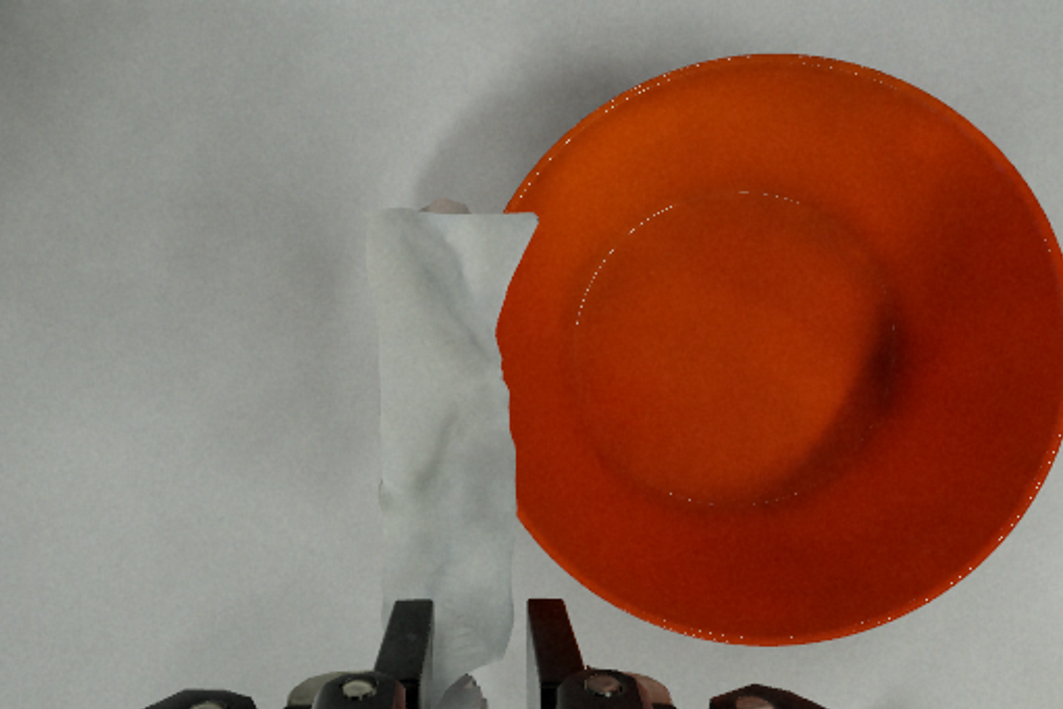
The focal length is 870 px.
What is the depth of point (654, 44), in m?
0.321
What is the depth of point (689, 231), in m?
0.320
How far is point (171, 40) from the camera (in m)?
0.348
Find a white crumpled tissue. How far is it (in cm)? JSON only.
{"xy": [471, 485], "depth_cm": 17.0}
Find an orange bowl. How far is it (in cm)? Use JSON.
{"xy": [685, 383], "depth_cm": 32.4}
